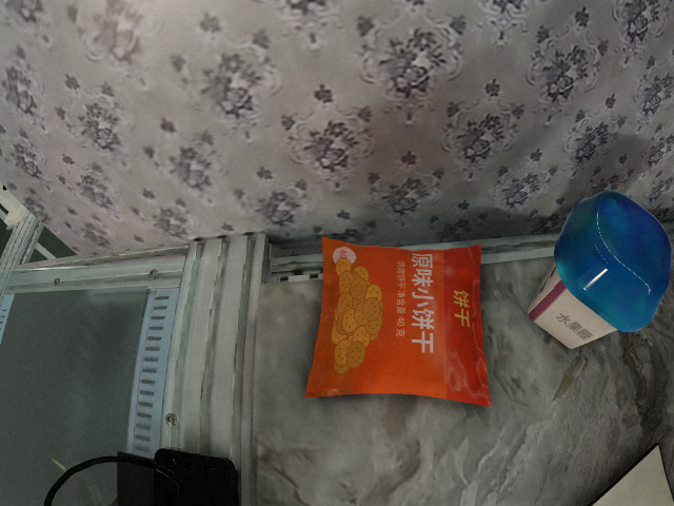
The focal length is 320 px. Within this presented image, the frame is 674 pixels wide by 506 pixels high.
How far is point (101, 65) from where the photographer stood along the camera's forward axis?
14.9 cm

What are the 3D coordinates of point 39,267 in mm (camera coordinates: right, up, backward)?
(-475, -23, -361)

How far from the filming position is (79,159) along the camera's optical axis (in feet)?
0.70

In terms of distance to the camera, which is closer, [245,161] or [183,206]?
[245,161]

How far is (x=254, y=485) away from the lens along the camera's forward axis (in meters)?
0.20

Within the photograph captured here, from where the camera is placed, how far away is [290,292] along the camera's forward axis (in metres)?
0.28

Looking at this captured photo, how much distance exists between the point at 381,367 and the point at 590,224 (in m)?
0.17

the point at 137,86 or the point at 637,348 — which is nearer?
the point at 137,86

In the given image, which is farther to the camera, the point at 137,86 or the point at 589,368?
the point at 589,368

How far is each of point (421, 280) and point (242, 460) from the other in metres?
0.20

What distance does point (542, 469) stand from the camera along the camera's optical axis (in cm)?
17.3

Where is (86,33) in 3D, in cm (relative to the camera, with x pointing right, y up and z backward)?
(-15.8, 13.9, -12.6)

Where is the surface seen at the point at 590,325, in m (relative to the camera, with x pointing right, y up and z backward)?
(0.180, -0.051, -0.176)

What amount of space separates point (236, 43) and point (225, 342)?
232 mm

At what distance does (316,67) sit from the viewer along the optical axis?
0.576 feet

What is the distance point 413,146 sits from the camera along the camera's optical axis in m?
0.23

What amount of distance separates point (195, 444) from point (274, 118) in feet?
0.86

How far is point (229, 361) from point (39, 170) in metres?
0.27

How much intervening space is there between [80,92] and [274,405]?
0.920 feet

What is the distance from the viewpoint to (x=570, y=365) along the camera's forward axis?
8.31 inches

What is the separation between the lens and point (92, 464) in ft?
0.38
